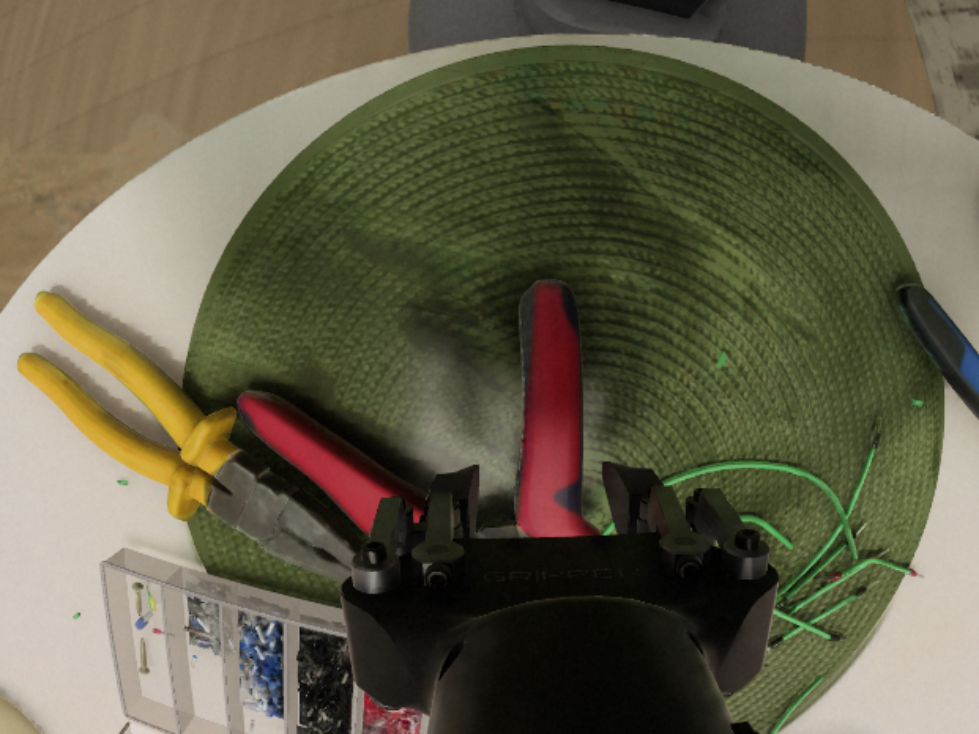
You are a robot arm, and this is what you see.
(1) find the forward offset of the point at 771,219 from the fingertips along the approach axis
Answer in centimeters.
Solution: 2.2
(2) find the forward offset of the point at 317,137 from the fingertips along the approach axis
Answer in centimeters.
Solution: 2.3
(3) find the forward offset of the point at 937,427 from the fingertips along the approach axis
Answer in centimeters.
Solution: 2.1
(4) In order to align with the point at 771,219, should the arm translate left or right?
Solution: right
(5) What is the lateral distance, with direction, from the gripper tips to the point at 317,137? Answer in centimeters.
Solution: 9.4 left
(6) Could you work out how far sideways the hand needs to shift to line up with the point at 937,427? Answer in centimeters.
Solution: 20.5 right
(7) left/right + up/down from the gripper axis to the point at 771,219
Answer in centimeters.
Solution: 10.1 right and 10.1 up
